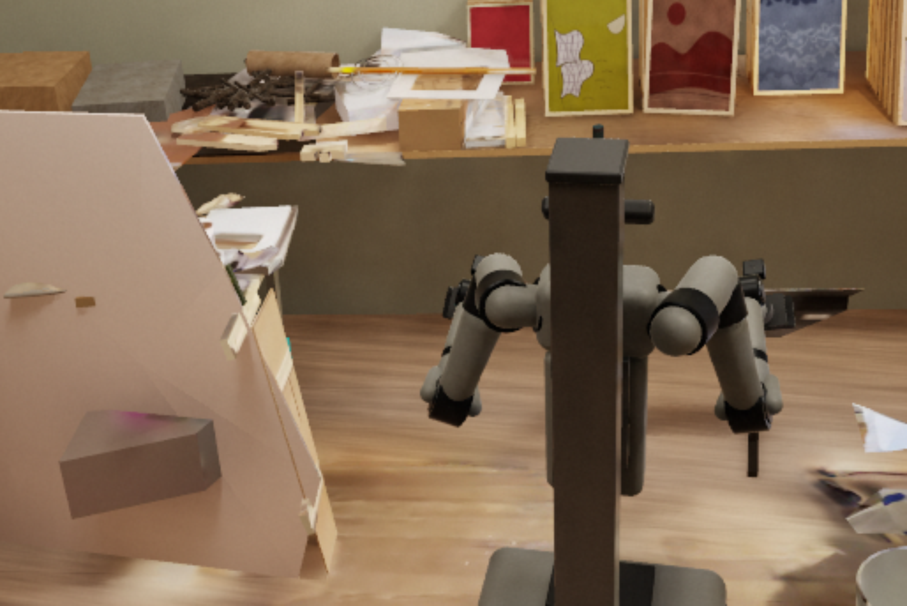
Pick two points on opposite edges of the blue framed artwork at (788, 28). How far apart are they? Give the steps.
True span ≈ 21.0 cm
Endpoints: (753, 28), (845, 30)
Span in pixels = sqrt((845 - 753)^2 + (30 - 28)^2) = 92 px
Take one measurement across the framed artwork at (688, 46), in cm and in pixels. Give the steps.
True span ≈ 20.7 cm
Endpoints: (646, 45), (737, 49)
Span in pixels = sqrt((737 - 646)^2 + (49 - 45)^2) = 91 px
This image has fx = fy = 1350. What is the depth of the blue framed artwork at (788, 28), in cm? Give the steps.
Depth = focal length * true span / span in pixels = 1350 * 21.0 / 92 = 308.2 cm
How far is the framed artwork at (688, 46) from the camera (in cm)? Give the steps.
Depth = focal length * true span / span in pixels = 1350 * 20.7 / 91 = 307.1 cm
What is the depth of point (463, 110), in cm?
311.4
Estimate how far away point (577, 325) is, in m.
2.061
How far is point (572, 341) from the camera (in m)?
2.077
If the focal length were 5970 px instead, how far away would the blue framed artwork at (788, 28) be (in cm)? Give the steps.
Depth = focal length * true span / span in pixels = 5970 * 21.0 / 92 = 1362.7 cm
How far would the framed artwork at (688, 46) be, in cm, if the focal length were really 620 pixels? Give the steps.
Depth = focal length * true span / span in pixels = 620 * 20.7 / 91 = 141.0 cm
